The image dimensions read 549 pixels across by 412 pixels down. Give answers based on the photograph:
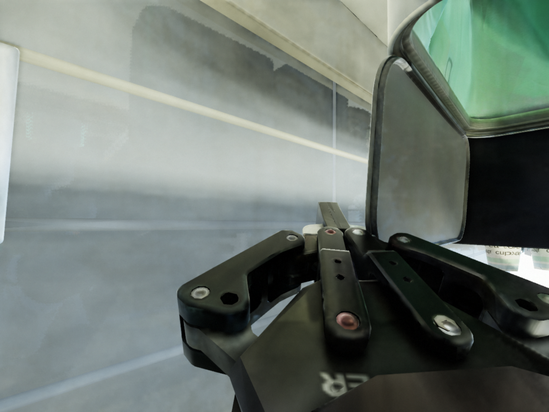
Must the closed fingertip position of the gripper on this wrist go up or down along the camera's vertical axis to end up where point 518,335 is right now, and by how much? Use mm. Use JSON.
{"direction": "down", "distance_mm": 33}

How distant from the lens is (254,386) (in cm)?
6.2

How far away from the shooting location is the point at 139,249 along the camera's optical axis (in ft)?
0.689

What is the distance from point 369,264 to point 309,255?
26mm

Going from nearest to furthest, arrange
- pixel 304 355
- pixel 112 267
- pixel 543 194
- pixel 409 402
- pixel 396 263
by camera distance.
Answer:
1. pixel 409 402
2. pixel 304 355
3. pixel 396 263
4. pixel 112 267
5. pixel 543 194

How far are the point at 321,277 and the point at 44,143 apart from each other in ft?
0.626

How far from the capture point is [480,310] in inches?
4.18

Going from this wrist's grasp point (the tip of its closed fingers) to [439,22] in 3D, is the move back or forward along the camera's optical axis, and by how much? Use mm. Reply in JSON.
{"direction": "forward", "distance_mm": 20}

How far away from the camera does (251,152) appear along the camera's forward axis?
0.288 meters

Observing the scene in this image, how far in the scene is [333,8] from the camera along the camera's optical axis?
1.214ft

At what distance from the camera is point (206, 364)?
0.089 meters

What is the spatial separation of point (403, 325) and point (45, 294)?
203mm

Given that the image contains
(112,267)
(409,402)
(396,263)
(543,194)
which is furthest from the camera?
(543,194)

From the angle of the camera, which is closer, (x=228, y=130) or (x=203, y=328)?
(x=203, y=328)

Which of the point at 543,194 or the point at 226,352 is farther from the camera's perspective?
the point at 543,194

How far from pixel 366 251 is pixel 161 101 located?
0.660ft

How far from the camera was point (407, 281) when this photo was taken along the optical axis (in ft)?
0.293

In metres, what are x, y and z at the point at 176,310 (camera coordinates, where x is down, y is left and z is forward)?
(0.086, 0.081, 0.228)

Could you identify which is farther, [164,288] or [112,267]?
[164,288]

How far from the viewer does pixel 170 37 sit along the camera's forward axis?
0.761 ft

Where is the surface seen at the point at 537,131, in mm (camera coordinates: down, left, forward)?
(-73, -257, 270)

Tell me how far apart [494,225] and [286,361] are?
0.319m

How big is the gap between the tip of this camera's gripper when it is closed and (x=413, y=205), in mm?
61

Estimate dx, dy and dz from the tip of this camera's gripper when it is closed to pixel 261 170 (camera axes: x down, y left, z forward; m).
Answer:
(-0.045, 0.045, 0.125)

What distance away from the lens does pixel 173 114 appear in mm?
232

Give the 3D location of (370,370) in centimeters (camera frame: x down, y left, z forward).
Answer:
(3.9, -2.3, 6.6)

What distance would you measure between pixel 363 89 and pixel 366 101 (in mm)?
43
